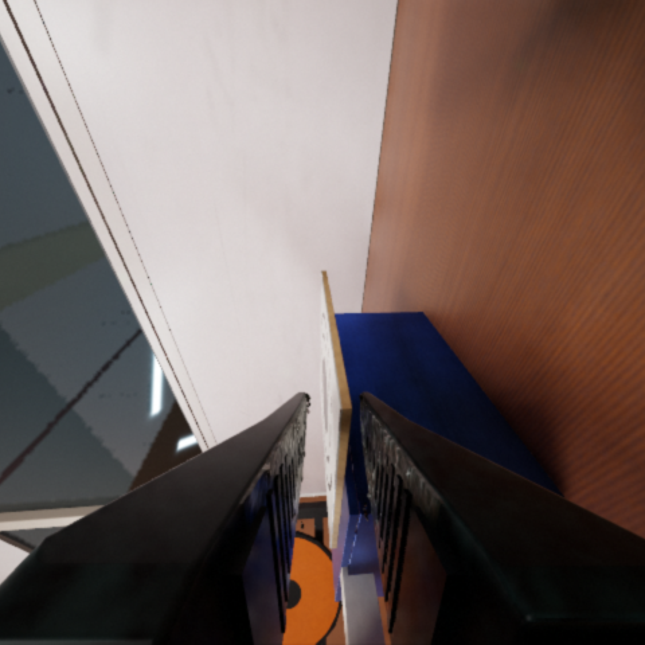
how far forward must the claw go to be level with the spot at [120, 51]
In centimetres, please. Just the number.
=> 25.0
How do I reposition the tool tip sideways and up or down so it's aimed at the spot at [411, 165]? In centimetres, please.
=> right: 7.5 and up: 12.9
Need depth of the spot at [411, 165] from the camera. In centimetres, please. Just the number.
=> 23.0
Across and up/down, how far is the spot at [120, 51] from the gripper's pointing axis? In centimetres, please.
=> left: 22.0 and up: 25.1
